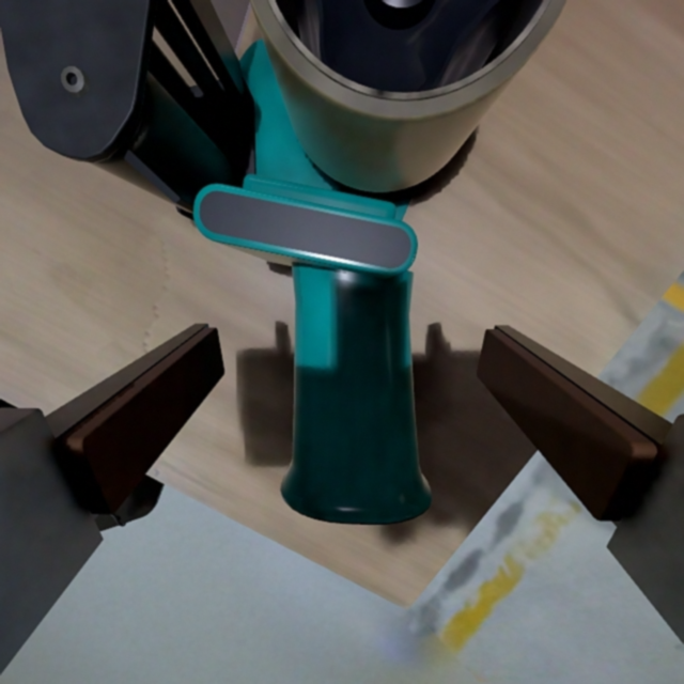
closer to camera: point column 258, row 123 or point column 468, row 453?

Point column 258, row 123.

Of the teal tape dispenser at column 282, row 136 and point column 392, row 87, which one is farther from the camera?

The teal tape dispenser at column 282, row 136.

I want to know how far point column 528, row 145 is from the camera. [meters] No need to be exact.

0.14 meters.

